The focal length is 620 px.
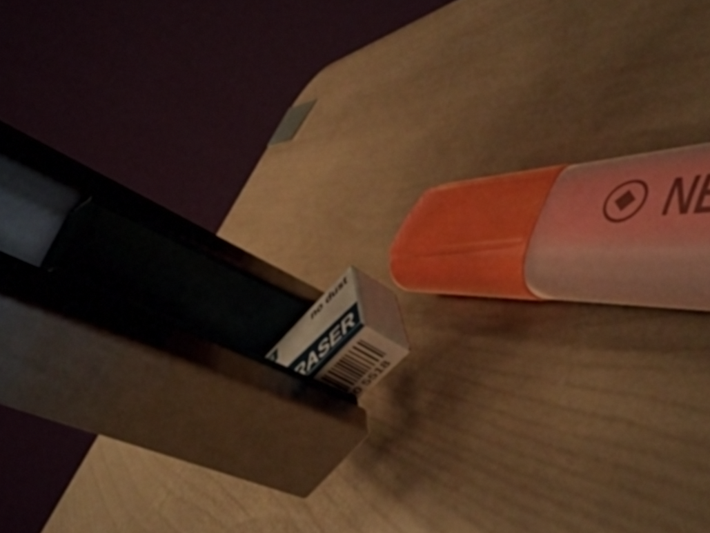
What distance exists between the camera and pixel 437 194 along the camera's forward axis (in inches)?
5.05

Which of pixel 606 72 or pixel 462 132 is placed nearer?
pixel 606 72

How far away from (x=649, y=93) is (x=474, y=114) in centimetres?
5.7

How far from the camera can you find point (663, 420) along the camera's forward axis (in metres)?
0.081

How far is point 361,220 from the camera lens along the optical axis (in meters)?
0.191

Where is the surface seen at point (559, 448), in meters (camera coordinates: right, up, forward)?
(0.031, -0.027, 0.092)

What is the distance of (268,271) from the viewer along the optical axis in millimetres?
119

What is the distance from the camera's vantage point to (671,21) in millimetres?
122

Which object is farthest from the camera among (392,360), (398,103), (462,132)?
(398,103)

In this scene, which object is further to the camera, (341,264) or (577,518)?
(341,264)

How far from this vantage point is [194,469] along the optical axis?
0.195 metres

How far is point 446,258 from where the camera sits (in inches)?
4.60

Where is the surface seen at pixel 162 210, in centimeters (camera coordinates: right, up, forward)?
(-3.4, 1.0, 11.2)

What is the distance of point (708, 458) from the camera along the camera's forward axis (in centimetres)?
7.4

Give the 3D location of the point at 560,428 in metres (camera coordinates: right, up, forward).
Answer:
(0.031, -0.025, 0.093)

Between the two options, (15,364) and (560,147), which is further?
(560,147)

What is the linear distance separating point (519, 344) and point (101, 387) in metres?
0.068

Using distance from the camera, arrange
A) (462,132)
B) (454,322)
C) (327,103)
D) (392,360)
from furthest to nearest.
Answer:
(327,103) > (462,132) > (454,322) > (392,360)

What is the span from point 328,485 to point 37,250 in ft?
0.244

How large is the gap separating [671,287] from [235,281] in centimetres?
7.0

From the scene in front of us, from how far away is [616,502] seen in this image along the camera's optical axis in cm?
8.0

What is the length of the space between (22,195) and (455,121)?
0.113 metres

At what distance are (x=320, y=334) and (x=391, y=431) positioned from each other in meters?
0.031
